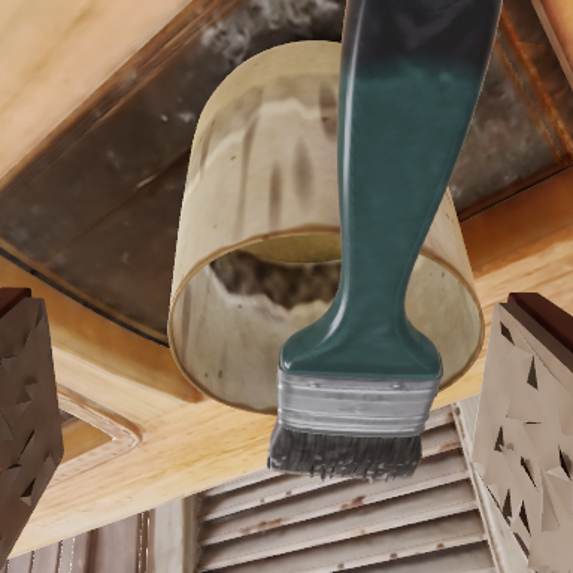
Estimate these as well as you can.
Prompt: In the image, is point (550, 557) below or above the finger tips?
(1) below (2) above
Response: 1

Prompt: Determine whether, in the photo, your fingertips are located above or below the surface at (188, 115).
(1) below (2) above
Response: 1

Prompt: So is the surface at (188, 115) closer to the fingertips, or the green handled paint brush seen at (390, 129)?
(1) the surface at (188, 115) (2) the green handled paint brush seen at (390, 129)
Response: 2

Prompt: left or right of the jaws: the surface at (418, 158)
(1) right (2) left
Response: 1

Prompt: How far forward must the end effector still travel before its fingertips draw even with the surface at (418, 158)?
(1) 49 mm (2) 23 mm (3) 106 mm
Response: 1

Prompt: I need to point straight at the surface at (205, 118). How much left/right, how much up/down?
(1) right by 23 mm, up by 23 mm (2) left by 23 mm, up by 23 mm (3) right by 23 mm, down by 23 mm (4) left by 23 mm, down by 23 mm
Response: 2

